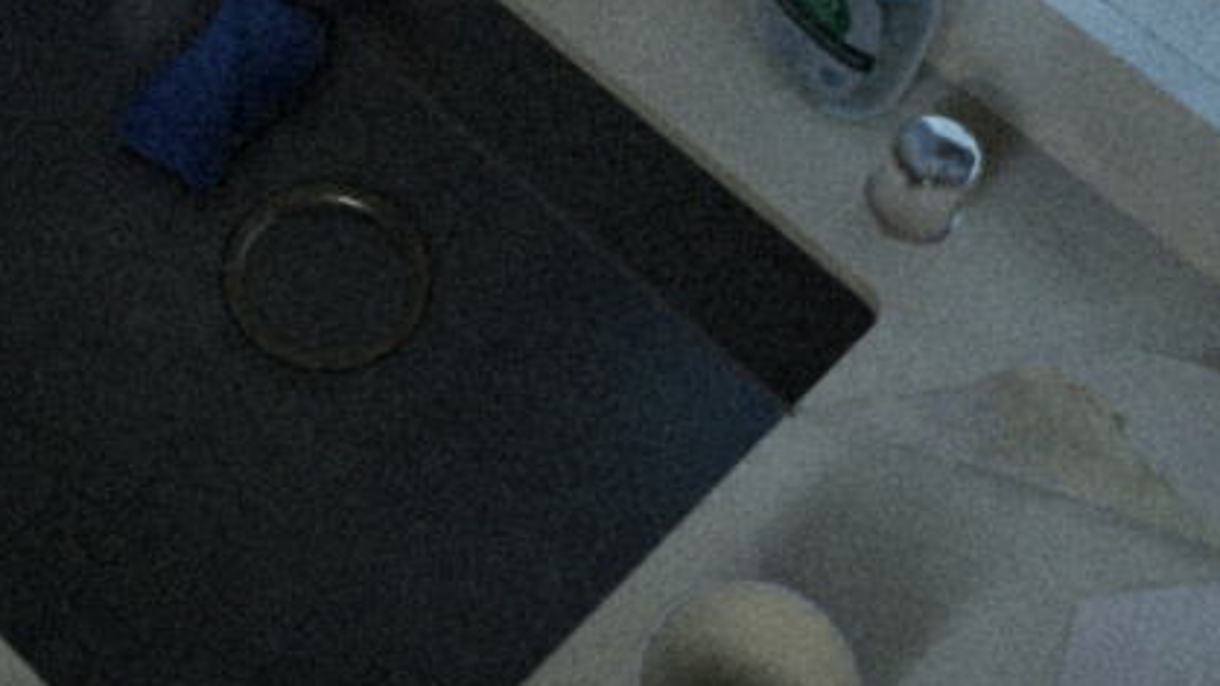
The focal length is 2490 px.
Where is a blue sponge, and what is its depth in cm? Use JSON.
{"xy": [252, 59], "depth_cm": 144.9}
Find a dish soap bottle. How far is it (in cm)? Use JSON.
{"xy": [862, 4], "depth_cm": 112.2}
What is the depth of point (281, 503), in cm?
132.4
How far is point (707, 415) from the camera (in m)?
1.345
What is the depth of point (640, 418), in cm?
134.5
